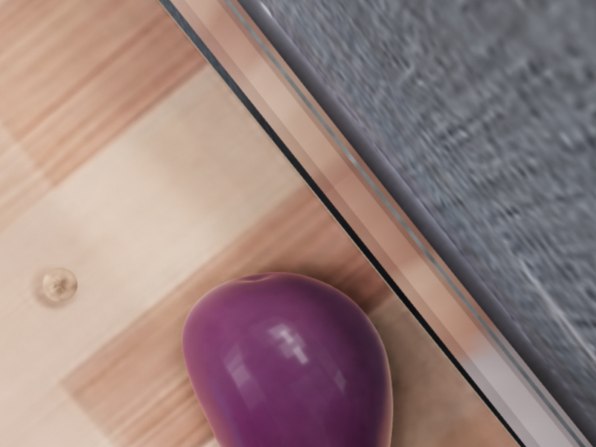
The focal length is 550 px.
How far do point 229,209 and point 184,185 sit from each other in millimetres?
11

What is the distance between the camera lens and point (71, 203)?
112mm

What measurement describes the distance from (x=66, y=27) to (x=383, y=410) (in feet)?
0.322

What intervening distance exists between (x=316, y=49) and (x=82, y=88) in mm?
52

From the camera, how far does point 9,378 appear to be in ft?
0.357

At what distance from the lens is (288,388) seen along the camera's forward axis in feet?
0.288

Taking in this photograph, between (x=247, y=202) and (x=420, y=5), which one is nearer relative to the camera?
(x=420, y=5)

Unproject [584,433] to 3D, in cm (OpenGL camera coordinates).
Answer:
(7.8, -5.7, -15.2)

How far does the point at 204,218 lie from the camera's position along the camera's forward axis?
11.5 cm

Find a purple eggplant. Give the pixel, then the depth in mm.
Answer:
(274, 350), 89 mm

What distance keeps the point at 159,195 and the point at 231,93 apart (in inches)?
1.02

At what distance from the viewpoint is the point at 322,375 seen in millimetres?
88

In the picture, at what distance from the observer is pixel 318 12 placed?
11.4cm

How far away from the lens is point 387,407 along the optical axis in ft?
0.320

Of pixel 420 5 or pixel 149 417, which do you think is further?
pixel 149 417

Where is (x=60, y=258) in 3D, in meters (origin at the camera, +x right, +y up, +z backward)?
(-0.049, -0.007, -0.111)

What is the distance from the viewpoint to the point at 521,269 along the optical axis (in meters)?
0.115

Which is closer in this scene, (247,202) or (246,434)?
(246,434)
